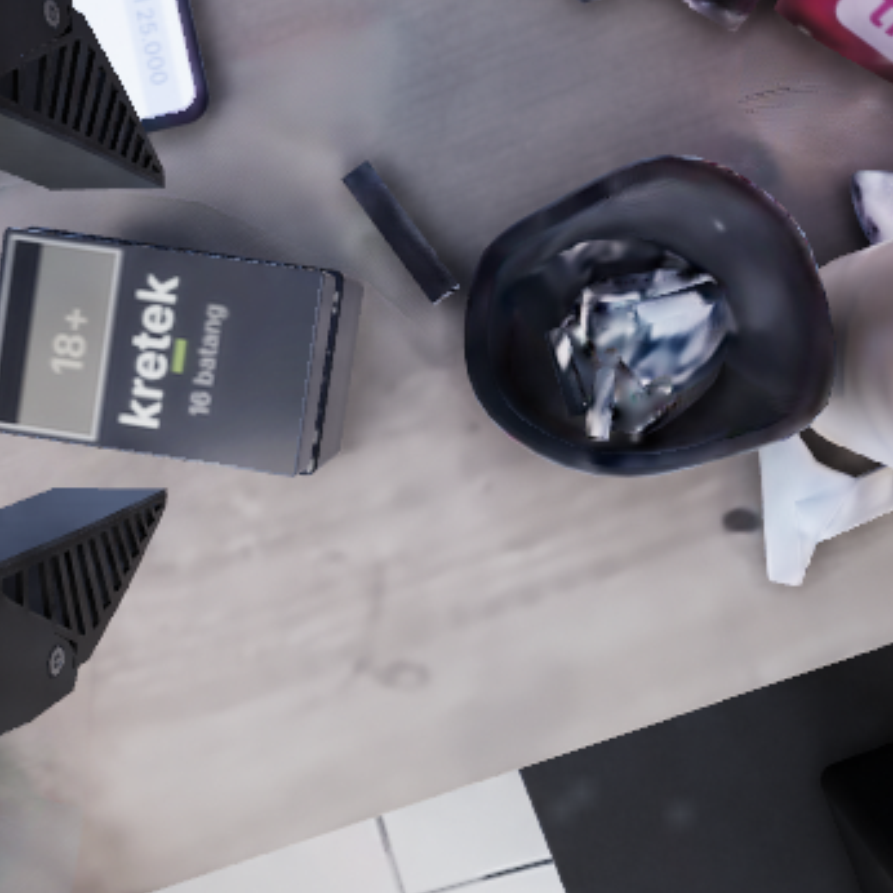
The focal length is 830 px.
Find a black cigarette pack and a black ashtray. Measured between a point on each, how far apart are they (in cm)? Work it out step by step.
Black cigarette pack: at (96, 360), depth ≈ 21.9 cm
Black ashtray: at (778, 303), depth ≈ 21.9 cm
Gap in the image plane ≈ 18.2 cm
Depth gap = 21.9 − 21.9 = 0.0 cm
Straight-line distance = √(gap in the image plane² + depth gap²) = √(18.2² + 0.0²) = 18.2 cm
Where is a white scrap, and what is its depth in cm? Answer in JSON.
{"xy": [793, 491], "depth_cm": 26.2}
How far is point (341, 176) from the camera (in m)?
0.274
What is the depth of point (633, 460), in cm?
23.5
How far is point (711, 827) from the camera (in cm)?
63.2
